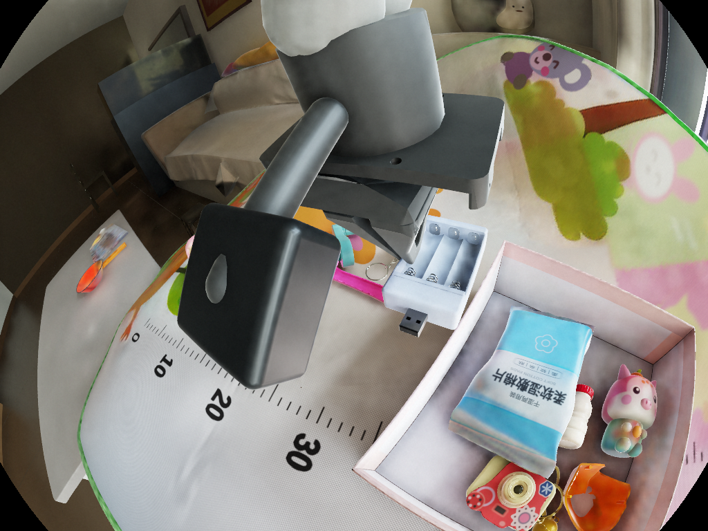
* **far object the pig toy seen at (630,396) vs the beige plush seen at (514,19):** the beige plush
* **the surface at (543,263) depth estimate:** 18.5cm
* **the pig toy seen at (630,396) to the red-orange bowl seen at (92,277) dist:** 129.9cm
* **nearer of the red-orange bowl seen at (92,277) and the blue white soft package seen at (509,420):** the blue white soft package
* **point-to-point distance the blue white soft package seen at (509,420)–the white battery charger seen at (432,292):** 9.7cm
